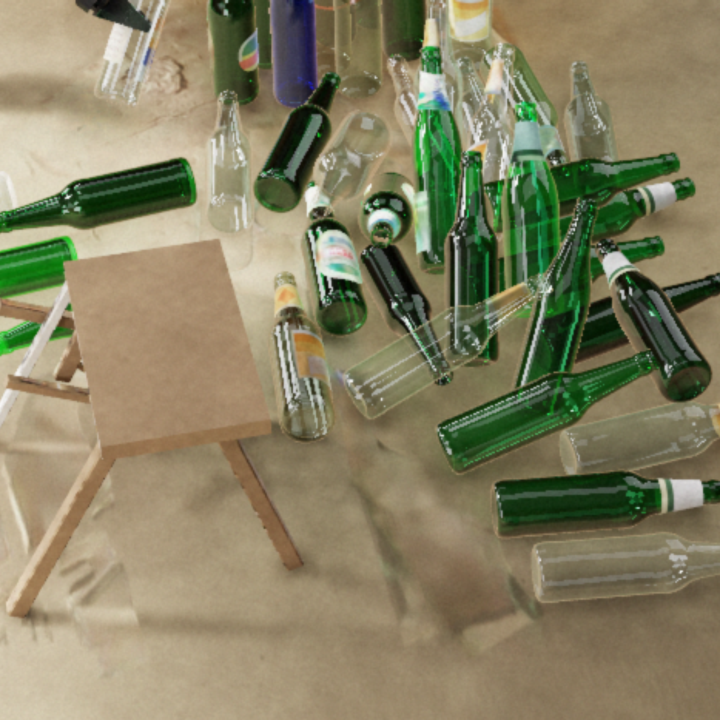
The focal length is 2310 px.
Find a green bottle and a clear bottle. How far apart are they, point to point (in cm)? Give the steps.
Green bottle: at (642, 304), depth ≈ 268.9 cm
Clear bottle: at (114, 77), depth ≈ 307.1 cm
Difference across the image ≈ 72.9 cm
Depth difference = 307.1 - 268.9 = 38.2 cm
Straight-line distance = sqrt(difference across the image^2 + depth difference^2) = sqrt(72.9^2 + 38.2^2) = 82.3 cm
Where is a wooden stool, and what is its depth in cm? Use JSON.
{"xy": [188, 361], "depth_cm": 242.3}
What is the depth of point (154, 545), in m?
2.58
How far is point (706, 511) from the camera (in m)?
2.61
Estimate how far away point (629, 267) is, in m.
2.75
